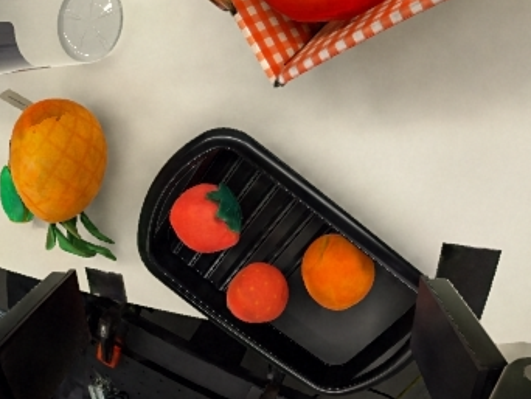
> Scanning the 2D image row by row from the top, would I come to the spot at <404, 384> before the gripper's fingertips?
no
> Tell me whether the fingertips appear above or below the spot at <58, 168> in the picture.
below
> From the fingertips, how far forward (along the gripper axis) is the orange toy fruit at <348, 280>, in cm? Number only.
16.3
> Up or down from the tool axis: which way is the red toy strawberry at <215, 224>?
down
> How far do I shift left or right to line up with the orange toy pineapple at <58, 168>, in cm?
left 16.0
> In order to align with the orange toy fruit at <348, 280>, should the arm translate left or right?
right
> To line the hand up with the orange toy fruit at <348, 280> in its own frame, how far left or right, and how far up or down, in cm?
right 5.5, down 7.8
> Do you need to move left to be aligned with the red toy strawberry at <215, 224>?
yes
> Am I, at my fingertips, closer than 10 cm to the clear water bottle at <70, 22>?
no
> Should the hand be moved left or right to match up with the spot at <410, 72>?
right
